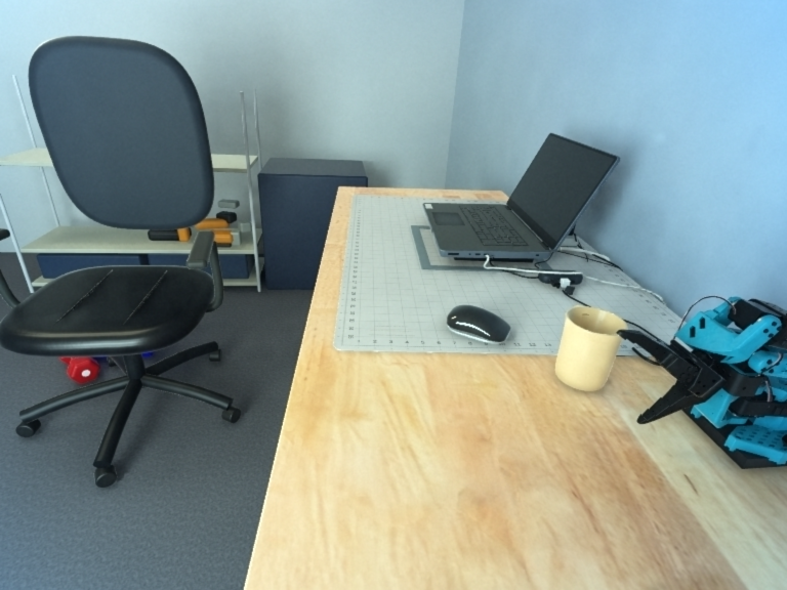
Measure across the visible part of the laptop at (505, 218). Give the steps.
Physical size ~ 40.7 cm
Edge pixels: (440, 255), (619, 156)
Size in pixels = sqrt((619 - 440)**2 + (255 - 156)**2) = 205 px
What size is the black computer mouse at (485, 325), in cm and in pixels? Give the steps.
Physical size ~ 10.2 cm
Edge pixels: (447, 314), (509, 332)
Size in pixels = sqrt((509 - 447)**2 + (332 - 314)**2) = 65 px
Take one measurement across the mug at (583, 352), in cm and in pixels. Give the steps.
Physical size ~ 11.8 cm
Edge pixels: (570, 385), (601, 309)
Size in pixels = sqrt((601 - 570)**2 + (385 - 309)**2) = 82 px
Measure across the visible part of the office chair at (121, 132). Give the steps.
Physical size ~ 60.5 cm
Edge pixels: (106, 36), (138, 229)
Size in pixels = sqrt((138 - 106)**2 + (229 - 36)**2) = 196 px
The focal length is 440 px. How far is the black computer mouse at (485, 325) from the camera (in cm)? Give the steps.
Distance = focal length * physical size / size in pixels = 440 * 10.2 / 65 = 69.0 cm
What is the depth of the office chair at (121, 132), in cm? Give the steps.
Distance = focal length * physical size / size in pixels = 440 * 60.5 / 196 = 135.8 cm
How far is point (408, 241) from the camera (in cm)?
111.8
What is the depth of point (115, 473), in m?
1.281
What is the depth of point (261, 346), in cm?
196.3
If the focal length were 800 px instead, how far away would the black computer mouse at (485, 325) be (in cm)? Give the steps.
Distance = focal length * physical size / size in pixels = 800 * 10.2 / 65 = 125.5 cm
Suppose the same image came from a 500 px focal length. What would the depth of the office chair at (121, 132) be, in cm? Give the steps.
Distance = focal length * physical size / size in pixels = 500 * 60.5 / 196 = 154.3 cm
